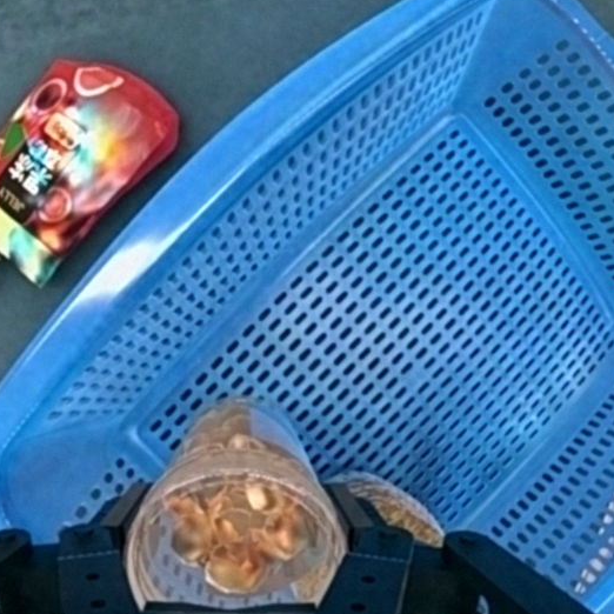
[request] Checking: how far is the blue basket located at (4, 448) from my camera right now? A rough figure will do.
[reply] 0.14 m
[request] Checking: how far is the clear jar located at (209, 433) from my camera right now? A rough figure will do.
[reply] 0.14 m
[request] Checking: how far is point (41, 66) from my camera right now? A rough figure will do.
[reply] 0.24 m
